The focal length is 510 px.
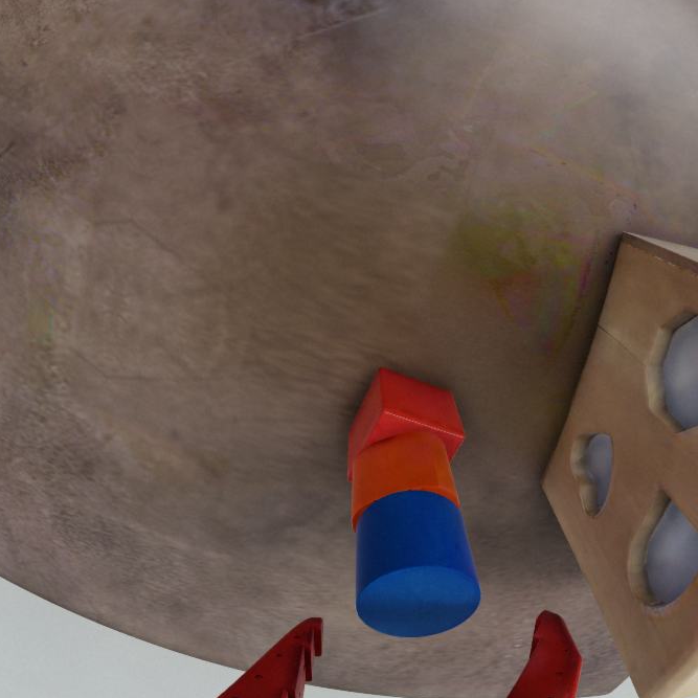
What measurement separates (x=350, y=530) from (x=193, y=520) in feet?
0.286

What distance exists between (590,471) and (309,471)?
0.448 feet

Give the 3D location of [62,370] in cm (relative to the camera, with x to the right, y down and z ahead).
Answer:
(-14.7, 1.6, 23.2)

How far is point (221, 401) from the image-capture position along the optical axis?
0.234m

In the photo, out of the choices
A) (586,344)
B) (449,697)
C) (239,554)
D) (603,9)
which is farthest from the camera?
(449,697)

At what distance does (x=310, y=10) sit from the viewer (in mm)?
165

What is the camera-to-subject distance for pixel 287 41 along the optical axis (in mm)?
170

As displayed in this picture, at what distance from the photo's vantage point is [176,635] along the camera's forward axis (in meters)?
0.318

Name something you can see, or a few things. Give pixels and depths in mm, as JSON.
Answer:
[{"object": "blue cylinder", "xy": [431, 571], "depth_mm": 130}, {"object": "red cube", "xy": [386, 403], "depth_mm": 194}, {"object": "orange rounded triangle block", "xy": [392, 453], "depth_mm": 183}]

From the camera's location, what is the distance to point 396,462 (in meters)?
0.177

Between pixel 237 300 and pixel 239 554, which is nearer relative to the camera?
pixel 237 300

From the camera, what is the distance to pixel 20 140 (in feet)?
0.610

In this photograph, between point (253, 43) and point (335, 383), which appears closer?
point (253, 43)

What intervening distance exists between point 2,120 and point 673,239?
0.323m

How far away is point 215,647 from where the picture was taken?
32.1 centimetres

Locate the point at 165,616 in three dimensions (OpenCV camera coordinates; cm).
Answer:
(-12.7, 19.3, 30.8)

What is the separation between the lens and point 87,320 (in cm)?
22.0

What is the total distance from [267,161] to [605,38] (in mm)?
154
